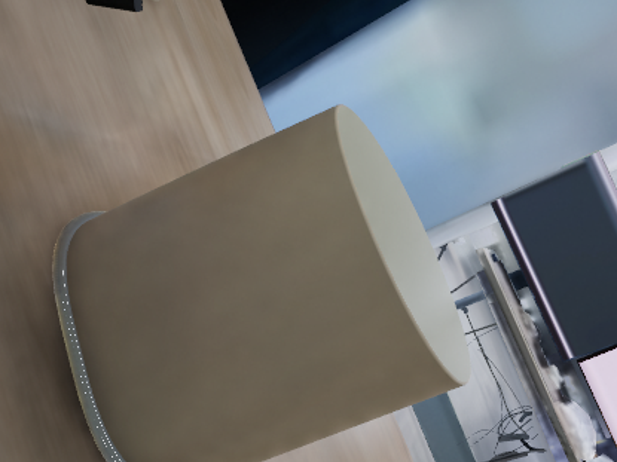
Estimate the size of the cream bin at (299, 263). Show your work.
Real span ≈ 16.4 cm
Opposite edges: (74, 379), (426, 234)
Apparent span = sqrt((426 - 74)^2 + (379 - 234)^2) = 381 px
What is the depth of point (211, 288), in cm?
19.1
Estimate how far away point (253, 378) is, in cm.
18.8
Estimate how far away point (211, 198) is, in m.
0.200
